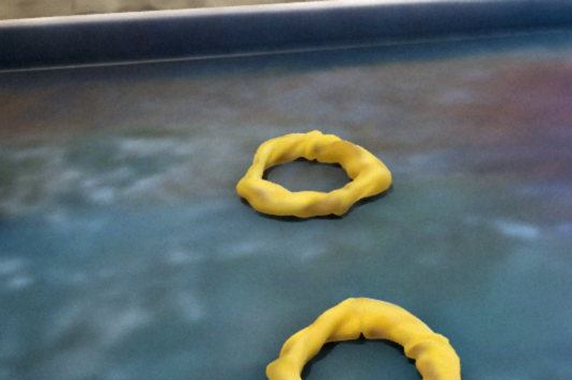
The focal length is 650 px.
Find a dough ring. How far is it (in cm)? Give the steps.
Location: (372, 184)
Endpoints: (241, 178), (387, 169)
Size in pixels = √((387 - 241)² + (178 - 169)²) = 146 px
Real size ≈ 6.3 cm
Distance = focal length × real size / size in pixels = 650 × 6.3 / 146 = 28.0 cm
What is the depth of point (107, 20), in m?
0.387
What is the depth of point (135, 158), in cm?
31.1
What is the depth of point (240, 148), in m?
0.317
